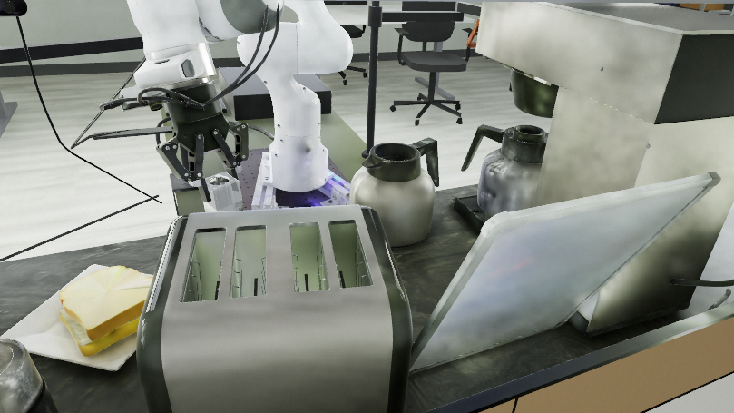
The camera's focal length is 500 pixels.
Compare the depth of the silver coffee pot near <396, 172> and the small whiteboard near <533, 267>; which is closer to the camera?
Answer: the small whiteboard
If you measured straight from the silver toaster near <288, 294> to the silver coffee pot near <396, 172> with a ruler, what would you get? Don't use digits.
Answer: forty-two centimetres
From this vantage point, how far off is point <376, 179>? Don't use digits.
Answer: ninety-one centimetres
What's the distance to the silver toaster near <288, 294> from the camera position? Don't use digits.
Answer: fifty-two centimetres
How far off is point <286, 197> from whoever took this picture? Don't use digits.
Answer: one hundred thirty centimetres
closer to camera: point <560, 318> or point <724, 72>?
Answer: point <724, 72>
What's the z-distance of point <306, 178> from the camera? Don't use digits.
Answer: one hundred twenty-three centimetres
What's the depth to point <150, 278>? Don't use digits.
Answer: seventy-nine centimetres
